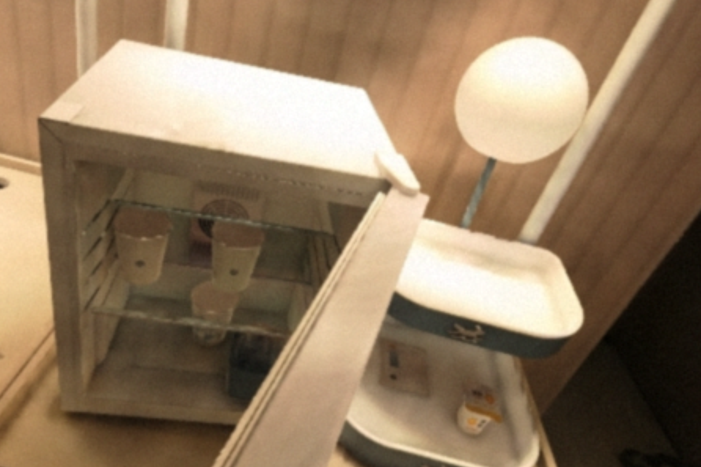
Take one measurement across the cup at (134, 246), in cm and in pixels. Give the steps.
Physical size ≈ 6.1 cm
Opposite edges: (116, 243), (164, 251)
Size in pixels = √((164 - 116)² + (251 - 243)²) = 49 px
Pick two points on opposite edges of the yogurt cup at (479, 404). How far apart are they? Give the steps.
Physical size ≈ 7.5 cm
Opposite edges: (479, 383), (479, 430)
Size in pixels = 430 - 383 = 47 px
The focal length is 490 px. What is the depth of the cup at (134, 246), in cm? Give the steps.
Distance = focal length · physical size / size in pixels = 490 · 6.1 / 49 = 61.0 cm
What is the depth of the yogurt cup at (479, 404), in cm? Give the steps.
Distance = focal length · physical size / size in pixels = 490 · 7.5 / 47 = 78.2 cm
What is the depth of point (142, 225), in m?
0.679
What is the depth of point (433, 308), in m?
0.684
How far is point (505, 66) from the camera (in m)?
0.724
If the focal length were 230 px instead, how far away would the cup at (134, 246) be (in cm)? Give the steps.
Distance = focal length · physical size / size in pixels = 230 · 6.1 / 49 = 28.6 cm
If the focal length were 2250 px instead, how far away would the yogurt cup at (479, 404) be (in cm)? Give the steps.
Distance = focal length · physical size / size in pixels = 2250 · 7.5 / 47 = 359.0 cm
